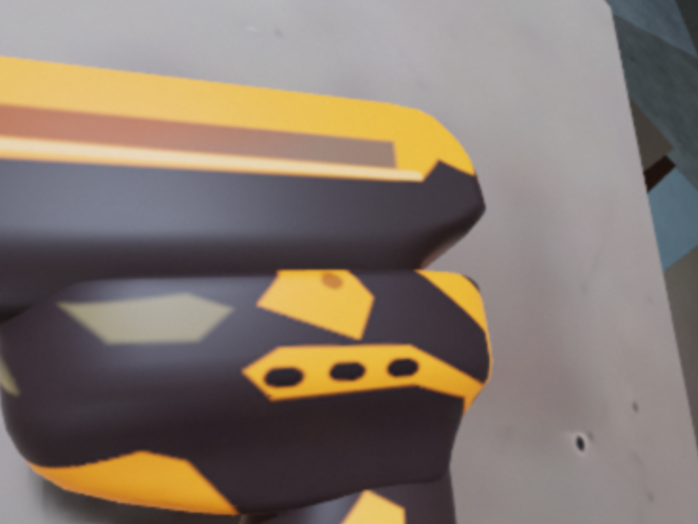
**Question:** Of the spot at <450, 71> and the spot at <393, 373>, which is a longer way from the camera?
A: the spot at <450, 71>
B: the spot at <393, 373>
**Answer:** A

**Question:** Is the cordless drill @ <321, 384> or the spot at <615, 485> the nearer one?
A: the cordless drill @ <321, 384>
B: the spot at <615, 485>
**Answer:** A

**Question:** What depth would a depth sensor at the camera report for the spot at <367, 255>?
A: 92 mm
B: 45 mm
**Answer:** A

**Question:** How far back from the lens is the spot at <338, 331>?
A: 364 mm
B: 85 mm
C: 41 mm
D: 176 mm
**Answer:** B

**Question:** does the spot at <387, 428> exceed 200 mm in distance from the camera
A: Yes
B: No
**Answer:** B

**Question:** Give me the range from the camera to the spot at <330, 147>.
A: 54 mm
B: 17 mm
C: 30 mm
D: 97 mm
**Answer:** D

